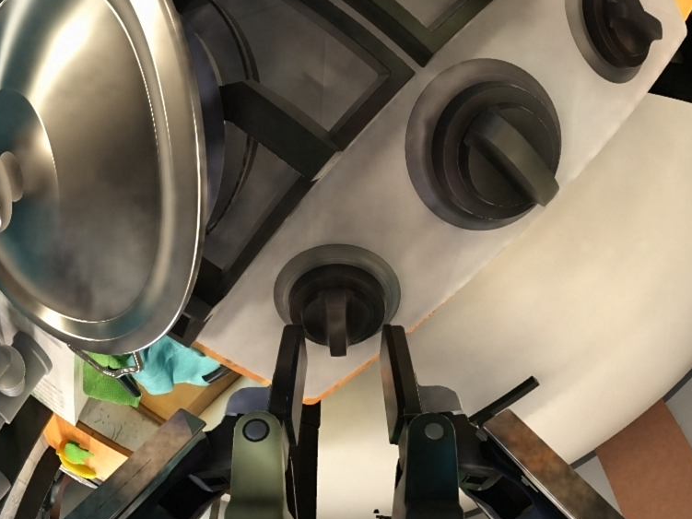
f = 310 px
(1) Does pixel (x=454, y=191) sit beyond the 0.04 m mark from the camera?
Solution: Yes
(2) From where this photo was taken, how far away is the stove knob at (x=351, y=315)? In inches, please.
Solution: Somewhere near 4.3 in.
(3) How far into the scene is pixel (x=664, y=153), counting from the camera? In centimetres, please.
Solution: Close to 60.2 cm.
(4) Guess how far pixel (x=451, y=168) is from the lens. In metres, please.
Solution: 0.084 m from the camera.
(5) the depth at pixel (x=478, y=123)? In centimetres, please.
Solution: 7.0 cm, roughly.
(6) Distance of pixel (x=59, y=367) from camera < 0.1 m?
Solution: No
